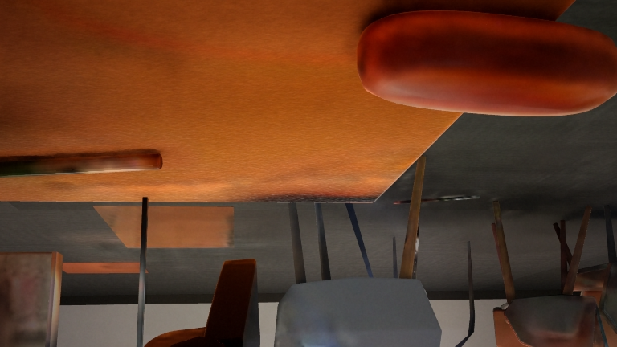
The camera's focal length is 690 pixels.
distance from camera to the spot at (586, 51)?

Approximately 20.4 centimeters.

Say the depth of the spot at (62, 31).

Approximately 20.7 centimeters.

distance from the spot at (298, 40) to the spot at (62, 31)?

Approximately 7.2 centimeters.

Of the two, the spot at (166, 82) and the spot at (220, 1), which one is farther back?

The spot at (166, 82).

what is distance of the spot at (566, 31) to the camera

Approximately 20.3 centimeters.

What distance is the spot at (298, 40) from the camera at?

Approximately 21.7 centimeters.

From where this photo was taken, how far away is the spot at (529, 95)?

Approximately 20.8 centimeters.

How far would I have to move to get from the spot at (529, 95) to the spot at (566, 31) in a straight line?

Approximately 2.1 centimeters.

